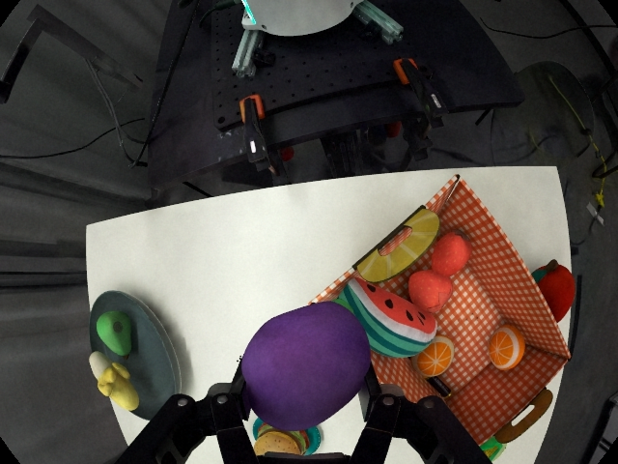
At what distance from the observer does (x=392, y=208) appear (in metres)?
0.31

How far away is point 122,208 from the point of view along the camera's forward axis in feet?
3.41

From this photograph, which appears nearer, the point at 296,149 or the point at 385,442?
the point at 385,442

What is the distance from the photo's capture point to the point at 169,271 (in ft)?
1.18

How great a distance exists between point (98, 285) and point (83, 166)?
0.77m

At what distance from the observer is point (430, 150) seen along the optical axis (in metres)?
1.04

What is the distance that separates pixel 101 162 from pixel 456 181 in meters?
1.34

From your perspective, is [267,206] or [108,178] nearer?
[267,206]

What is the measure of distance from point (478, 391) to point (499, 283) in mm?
147

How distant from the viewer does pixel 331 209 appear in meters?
0.32

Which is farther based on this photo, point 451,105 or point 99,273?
point 99,273

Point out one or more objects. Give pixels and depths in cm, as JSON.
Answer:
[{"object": "banana plush toy", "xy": [110, 387], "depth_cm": 26.7}, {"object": "strawberry plush toy", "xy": [452, 262], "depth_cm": 23.1}, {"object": "purple eggplant plush toy", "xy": [312, 342], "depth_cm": 11.0}, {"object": "battery", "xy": [444, 392], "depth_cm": 25.1}]

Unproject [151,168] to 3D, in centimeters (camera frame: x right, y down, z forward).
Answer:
(-24.9, -10.0, 34.0)

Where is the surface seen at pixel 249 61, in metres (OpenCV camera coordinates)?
(-0.080, -0.229, 0.283)

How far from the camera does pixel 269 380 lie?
0.337ft

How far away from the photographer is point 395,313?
0.688 feet

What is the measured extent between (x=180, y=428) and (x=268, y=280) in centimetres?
24.2

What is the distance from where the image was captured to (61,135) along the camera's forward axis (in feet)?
2.15
